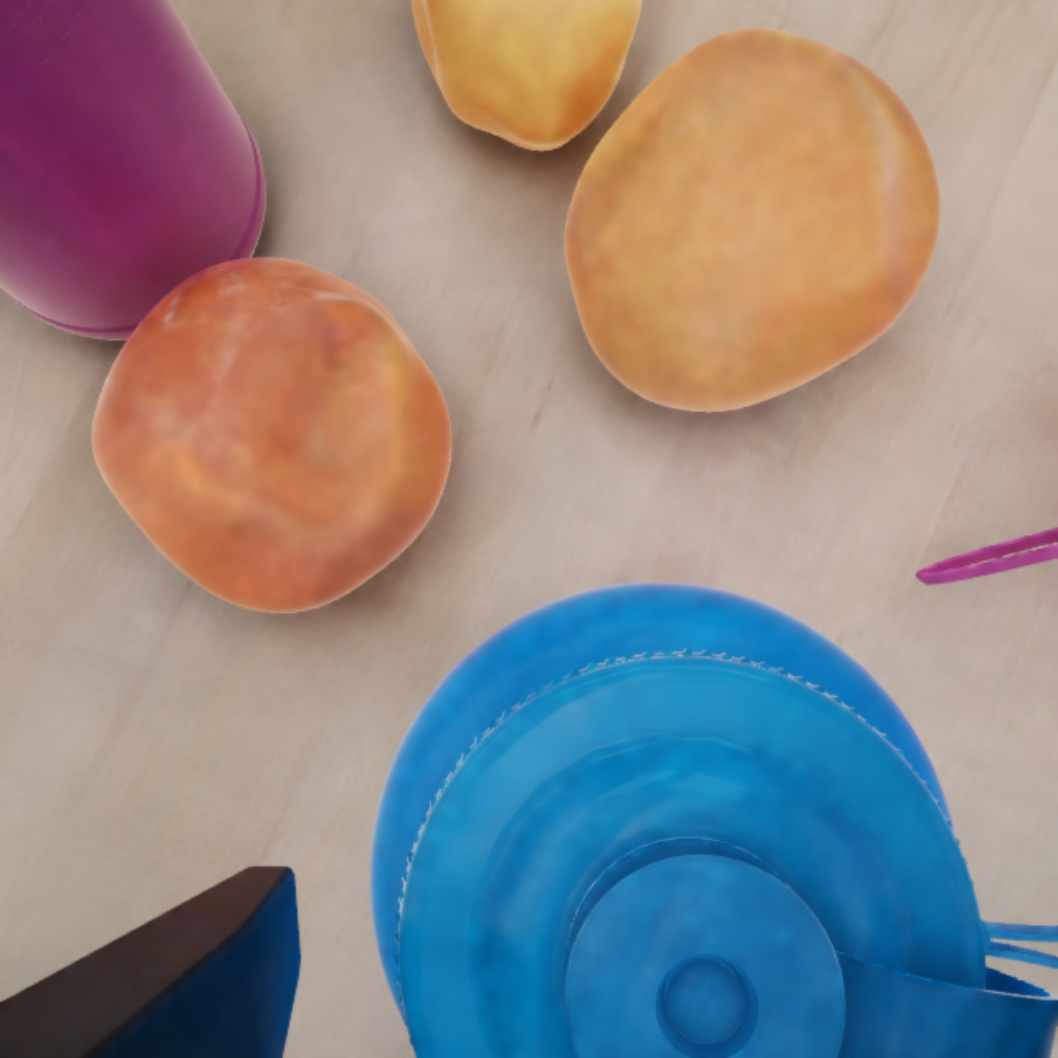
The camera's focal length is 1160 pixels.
Question: What distance separates the red orange fruit at pixel (276, 415) from the camera?
Answer: About 221 millimetres

Question: Could you tell me the width of the orange fruit at pixel (799, 265)?
Answer: About 77 millimetres

Question: What does the red orange fruit at pixel (276, 415) measure across?
Answer: About 70 millimetres

Question: How far apart, point to point, are the orange fruit at pixel (799, 265) and the red orange fruit at pixel (276, 415)?
Answer: About 103 millimetres

